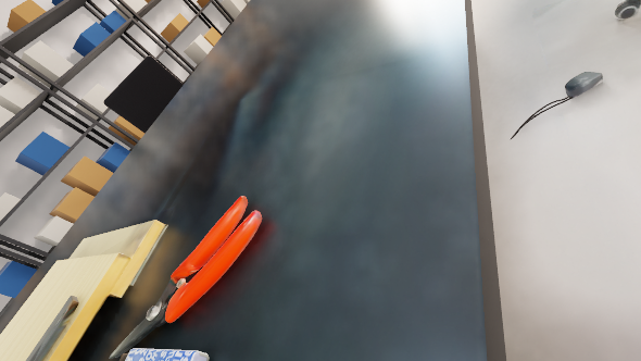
What distance separates the surface at (267, 243) from the camera? Round it. -> Around 22 centimetres.
Depth of the red handled shears @ (174, 306) from the viewer? Round it. -> Maybe 23 centimetres.
What depth would a depth sensor at the camera report for the grey corded gadget @ (581, 85)? Round it. -> Estimated at 101 centimetres.
camera distance: the surface at (341, 79) less than the surface at (445, 164)? Write 1 for yes and 0 for no. -> 0
closer to camera: the surface at (288, 57) or the surface at (101, 202)? -> I'd say the surface at (288, 57).
distance camera the surface at (229, 97)
Round it. -> 56 centimetres or so.
